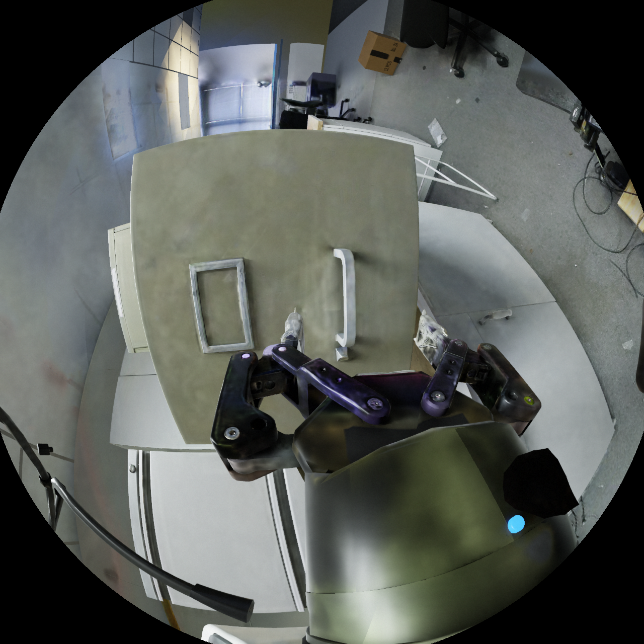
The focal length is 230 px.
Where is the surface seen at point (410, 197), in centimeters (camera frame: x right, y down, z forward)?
(9.5, -13.4, 21.6)

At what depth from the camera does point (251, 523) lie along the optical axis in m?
0.316

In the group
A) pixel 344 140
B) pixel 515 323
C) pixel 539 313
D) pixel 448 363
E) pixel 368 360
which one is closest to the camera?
pixel 448 363

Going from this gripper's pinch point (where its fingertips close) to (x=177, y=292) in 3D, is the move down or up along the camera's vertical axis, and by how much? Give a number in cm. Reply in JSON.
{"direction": "up", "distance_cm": 2.9}

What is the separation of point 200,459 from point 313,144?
1.816ft

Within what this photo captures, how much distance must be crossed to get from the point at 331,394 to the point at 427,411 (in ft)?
0.123

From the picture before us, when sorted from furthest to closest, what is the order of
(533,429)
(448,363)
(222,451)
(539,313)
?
1. (539,313)
2. (533,429)
3. (448,363)
4. (222,451)

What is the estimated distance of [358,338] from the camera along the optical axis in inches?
9.84

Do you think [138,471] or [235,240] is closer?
[235,240]

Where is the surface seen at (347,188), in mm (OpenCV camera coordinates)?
(25, -129, 202)

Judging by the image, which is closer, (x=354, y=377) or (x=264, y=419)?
(x=264, y=419)

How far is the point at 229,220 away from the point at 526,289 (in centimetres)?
92.3

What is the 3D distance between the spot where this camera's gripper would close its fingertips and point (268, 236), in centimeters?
11.2

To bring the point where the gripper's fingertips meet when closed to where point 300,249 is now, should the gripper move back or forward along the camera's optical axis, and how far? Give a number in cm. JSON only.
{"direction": "forward", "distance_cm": 3.4}

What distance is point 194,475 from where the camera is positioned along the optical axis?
35.7cm

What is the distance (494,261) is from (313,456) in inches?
36.20

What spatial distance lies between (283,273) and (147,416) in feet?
3.673

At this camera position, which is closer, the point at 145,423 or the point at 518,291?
the point at 518,291

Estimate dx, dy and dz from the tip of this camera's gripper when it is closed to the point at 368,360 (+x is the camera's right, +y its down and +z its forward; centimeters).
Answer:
(2.5, 4.5, 8.5)

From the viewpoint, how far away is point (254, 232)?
19.7 centimetres

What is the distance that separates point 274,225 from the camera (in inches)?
7.82

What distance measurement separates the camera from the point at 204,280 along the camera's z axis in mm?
198

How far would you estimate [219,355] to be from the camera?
0.221m

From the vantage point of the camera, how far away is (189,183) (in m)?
0.168

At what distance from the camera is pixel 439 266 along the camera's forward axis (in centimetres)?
59.1

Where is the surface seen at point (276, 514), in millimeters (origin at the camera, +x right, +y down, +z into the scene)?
(-86, 365, 332)

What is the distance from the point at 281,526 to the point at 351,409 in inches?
17.07
